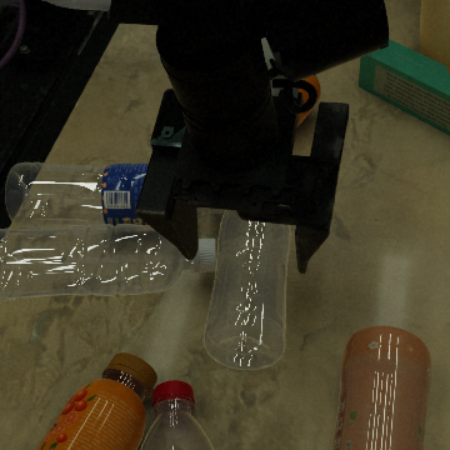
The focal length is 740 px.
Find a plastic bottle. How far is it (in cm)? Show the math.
Position in the image: (390, 355)
Edges: (340, 385), (428, 395)
Apparent size = √((428 − 340)² + (395 − 385)²) = 89 px
Physical size ≈ 6.3 cm
Distance from the camera = focal length × physical size / apparent size = 740 × 6.3 / 89 = 52.4 cm
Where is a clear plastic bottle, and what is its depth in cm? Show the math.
Position in the image: (241, 323)
Edges: (213, 286), (286, 297)
Apparent size = √((286 − 213)² + (297 − 286)²) = 74 px
Physical size ≈ 6.0 cm
Distance from the camera = focal length × physical size / apparent size = 740 × 6.0 / 74 = 60.0 cm
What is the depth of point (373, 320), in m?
0.636
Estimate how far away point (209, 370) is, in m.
0.616
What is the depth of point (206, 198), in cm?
48.3
